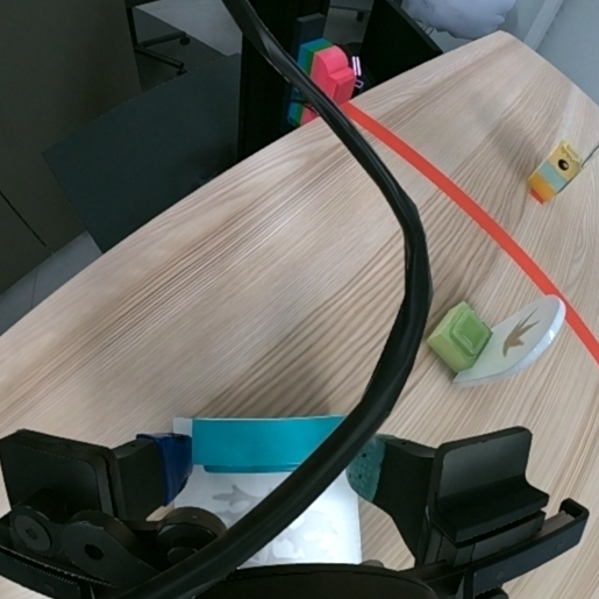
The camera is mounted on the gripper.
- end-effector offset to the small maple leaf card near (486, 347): right 140 millimetres, up 35 millimetres, forward 37 millimetres
